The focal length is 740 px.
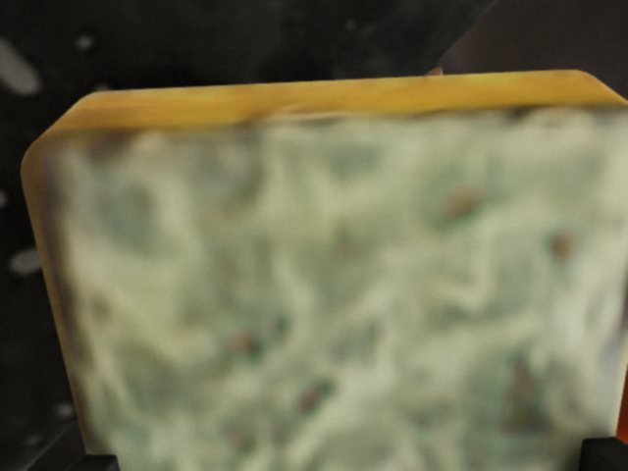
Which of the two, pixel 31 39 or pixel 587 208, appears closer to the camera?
pixel 587 208

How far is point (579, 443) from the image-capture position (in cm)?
9.7

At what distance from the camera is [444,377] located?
0.09 metres

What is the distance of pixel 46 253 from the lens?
0.09 metres

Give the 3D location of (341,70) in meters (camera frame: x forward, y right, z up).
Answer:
(0.158, 0.006, 0.035)

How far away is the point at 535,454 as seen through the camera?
0.323ft

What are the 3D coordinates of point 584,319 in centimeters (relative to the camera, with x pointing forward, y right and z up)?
(8.9, 3.3, -1.0)

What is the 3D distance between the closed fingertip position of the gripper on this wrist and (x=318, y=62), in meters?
0.08

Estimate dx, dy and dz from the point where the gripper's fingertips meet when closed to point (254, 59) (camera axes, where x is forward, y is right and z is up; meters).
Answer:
(0.039, -0.017, 0.070)

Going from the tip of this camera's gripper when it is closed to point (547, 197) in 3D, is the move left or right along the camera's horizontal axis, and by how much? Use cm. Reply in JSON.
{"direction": "right", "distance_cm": 2.1}

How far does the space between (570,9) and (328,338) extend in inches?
10.99

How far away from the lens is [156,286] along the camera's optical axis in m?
0.09

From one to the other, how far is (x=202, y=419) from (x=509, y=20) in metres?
0.27

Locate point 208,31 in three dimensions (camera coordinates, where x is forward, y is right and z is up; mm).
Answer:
(150, -21, 41)

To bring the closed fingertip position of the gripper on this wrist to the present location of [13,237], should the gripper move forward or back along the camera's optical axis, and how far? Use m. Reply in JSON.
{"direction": "forward", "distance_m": 0.039}

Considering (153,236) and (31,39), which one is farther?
(31,39)

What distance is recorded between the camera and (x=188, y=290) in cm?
8.8

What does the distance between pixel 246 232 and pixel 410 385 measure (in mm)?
29

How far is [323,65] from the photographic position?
157 millimetres

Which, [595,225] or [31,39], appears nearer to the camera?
[595,225]

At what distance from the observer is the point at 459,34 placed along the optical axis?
16.1 centimetres

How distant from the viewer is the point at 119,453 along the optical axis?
9.9 cm

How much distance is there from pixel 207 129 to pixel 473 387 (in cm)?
4.6

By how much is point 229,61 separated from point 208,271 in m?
0.08

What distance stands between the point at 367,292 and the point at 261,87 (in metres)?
0.03
